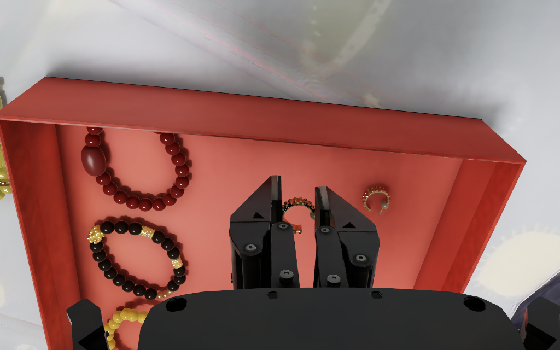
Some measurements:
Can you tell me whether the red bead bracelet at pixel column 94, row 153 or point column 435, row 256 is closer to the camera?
red bead bracelet at pixel column 94, row 153

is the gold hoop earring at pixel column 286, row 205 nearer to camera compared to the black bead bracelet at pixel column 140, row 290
Yes

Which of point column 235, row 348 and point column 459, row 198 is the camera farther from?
point column 459, row 198

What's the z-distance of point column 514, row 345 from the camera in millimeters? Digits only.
83

